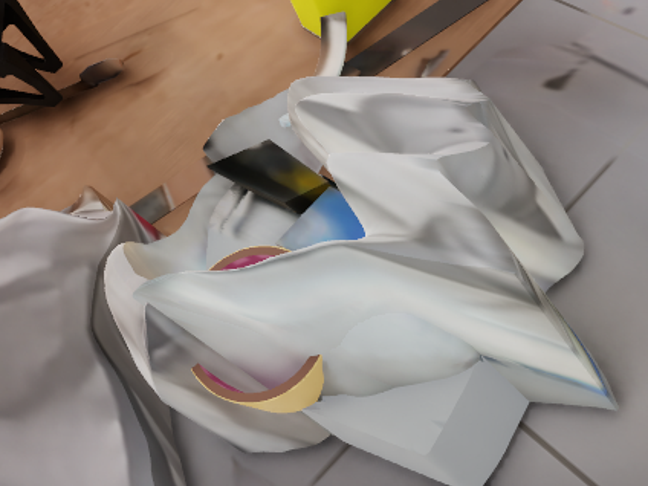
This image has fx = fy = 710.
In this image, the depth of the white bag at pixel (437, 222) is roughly 0.326 metres.
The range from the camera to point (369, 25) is 0.588 metres.
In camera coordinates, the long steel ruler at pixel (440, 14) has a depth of 0.568 metres.
